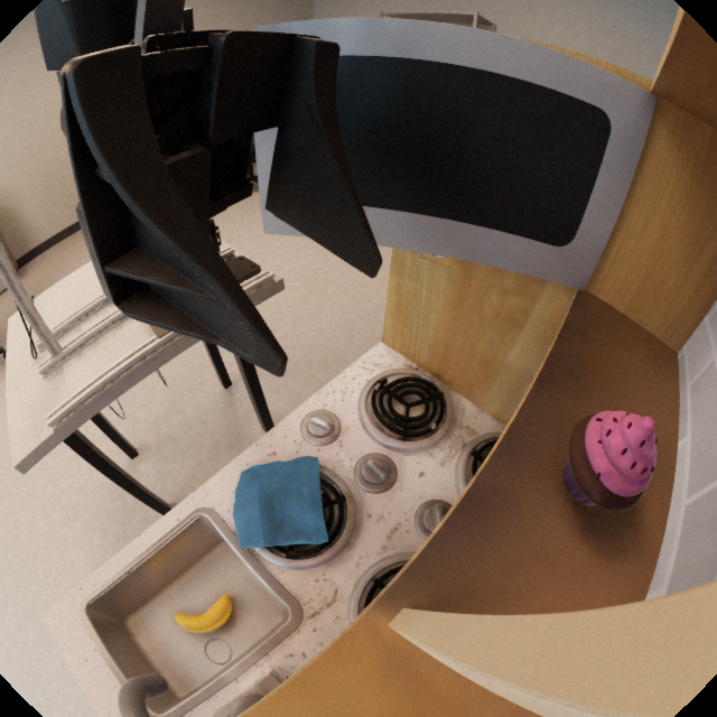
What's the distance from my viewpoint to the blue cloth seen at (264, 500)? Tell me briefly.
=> The camera is 329 mm from the blue cloth seen at (264, 500).
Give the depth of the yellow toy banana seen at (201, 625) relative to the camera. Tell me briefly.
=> Roughly 272 mm.
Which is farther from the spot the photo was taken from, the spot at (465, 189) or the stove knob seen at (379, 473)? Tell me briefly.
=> The stove knob seen at (379, 473) sits farther back.
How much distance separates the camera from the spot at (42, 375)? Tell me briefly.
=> 369 mm, roughly.
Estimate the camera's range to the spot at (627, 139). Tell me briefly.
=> The depth is 147 mm.
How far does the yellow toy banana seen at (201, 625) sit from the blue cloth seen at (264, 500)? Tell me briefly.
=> Roughly 197 mm.
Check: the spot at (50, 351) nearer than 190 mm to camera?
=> nope
